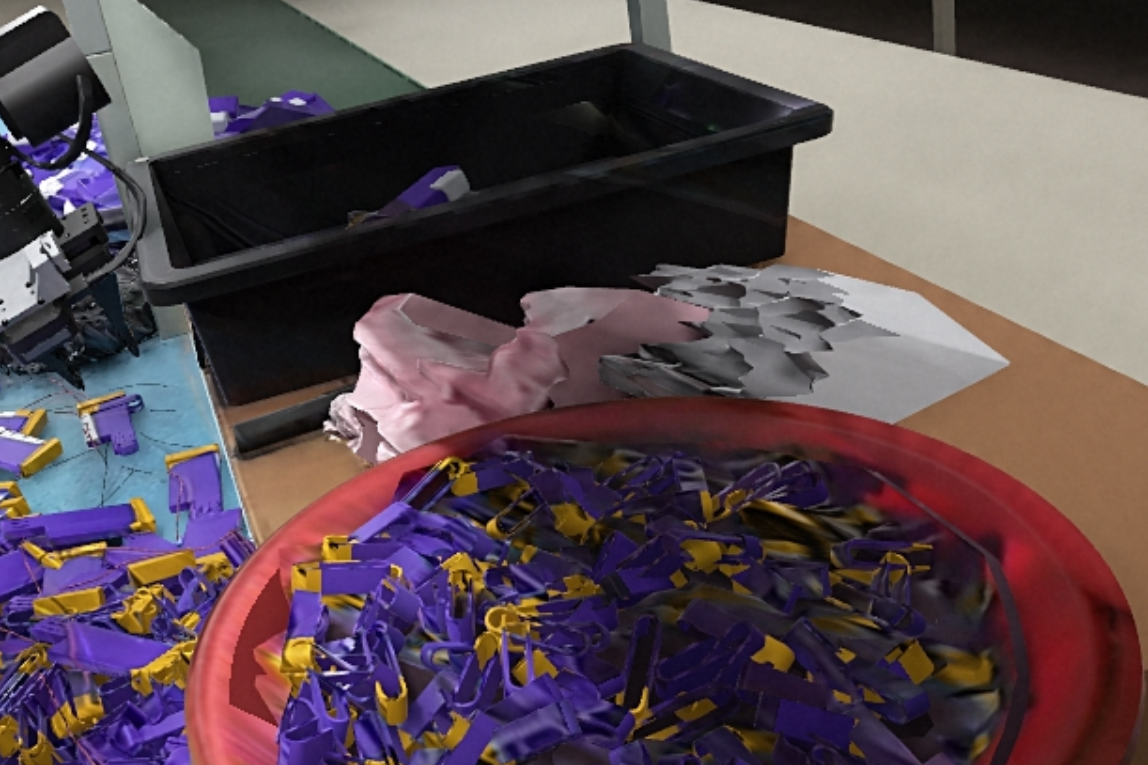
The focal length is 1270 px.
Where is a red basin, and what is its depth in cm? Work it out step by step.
Pixel: (1098, 702)
Endpoints: (184, 701), (1143, 701)
Span in pixels = 1143 - 184 = 959 px
True span: about 30.2 cm
Depth = focal length * true span / span in pixels = 1270 * 30.2 / 959 = 40.0 cm
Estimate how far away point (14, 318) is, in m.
0.75
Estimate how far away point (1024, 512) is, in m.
0.47
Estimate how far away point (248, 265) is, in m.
0.70
